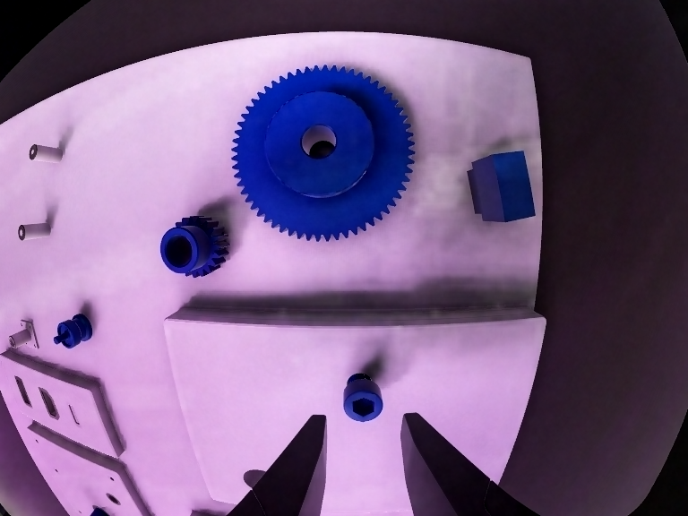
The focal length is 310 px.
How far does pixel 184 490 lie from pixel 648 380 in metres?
0.32

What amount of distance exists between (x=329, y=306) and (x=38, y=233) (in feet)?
0.50

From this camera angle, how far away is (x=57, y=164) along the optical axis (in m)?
0.10

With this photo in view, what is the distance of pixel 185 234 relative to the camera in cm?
9.0

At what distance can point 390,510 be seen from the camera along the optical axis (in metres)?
0.12

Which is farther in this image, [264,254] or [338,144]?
[264,254]

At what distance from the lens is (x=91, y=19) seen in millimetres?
98

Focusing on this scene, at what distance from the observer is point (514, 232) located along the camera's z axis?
0.11 m

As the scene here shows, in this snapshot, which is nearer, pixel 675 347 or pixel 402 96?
pixel 402 96

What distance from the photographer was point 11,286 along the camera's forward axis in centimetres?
11.4

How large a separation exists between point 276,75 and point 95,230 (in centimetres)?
10.6

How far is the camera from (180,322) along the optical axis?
0.333 feet

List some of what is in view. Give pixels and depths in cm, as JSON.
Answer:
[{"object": "blue rectangular block", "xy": [503, 182], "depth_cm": 8.2}, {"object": "small blue bolt", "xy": [358, 389], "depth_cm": 9.1}]

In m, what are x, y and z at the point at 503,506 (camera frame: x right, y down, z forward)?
(0.029, 0.046, 0.038)

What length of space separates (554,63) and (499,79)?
0.148ft

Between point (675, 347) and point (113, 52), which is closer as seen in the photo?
point (113, 52)

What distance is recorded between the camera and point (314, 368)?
104 mm

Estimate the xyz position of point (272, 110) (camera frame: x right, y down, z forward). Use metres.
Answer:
(-0.024, -0.050, 0.095)
